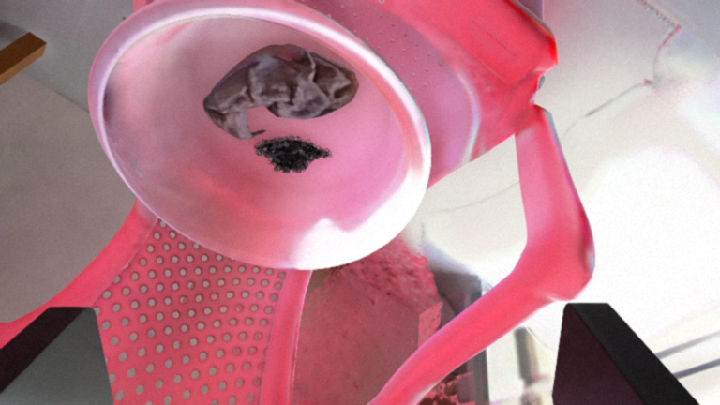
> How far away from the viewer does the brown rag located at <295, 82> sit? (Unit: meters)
Approximately 0.520 m.
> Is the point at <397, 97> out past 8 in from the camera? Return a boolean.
true
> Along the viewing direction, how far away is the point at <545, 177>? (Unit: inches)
Depth: 18.0 in.
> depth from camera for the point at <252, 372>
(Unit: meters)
About 0.570 m from the camera.
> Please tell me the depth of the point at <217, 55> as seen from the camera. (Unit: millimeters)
I'd say 544 mm.
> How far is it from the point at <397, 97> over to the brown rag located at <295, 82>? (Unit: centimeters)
Looks like 13.9 cm.
